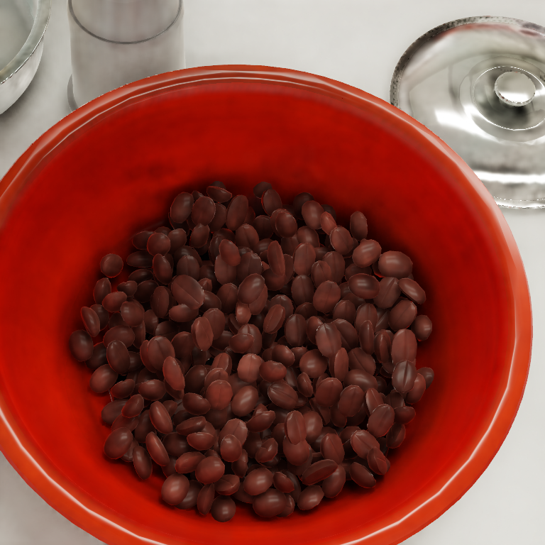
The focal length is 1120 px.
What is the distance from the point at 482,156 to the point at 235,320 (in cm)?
11.8

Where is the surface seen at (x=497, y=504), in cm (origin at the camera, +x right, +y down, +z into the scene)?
(7.1, 7.3, 35.2)

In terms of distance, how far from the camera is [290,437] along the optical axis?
0.326 meters

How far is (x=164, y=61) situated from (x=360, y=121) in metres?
0.072

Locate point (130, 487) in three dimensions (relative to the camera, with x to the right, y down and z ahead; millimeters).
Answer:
(-42, 64, 331)

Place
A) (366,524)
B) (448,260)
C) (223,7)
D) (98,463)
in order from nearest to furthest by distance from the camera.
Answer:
(366,524)
(98,463)
(448,260)
(223,7)

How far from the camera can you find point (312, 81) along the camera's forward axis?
1.163 feet

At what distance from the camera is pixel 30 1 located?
426 mm

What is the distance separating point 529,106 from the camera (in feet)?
1.376

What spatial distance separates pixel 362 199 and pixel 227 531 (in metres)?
0.119

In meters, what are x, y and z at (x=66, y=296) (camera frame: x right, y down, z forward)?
(-0.066, 0.008, 0.355)

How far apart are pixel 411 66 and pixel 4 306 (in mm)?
190

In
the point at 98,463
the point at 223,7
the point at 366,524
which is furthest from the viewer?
the point at 223,7

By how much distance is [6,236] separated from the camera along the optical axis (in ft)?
1.059

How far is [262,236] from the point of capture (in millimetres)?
379

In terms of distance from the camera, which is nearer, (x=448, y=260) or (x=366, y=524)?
(x=366, y=524)

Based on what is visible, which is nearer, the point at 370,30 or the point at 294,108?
the point at 294,108

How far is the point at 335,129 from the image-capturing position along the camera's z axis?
0.361 m

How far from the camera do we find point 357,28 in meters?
0.440

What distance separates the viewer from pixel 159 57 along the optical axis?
14.68 inches

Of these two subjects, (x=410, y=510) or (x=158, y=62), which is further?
(x=158, y=62)

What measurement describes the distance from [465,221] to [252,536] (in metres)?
0.114
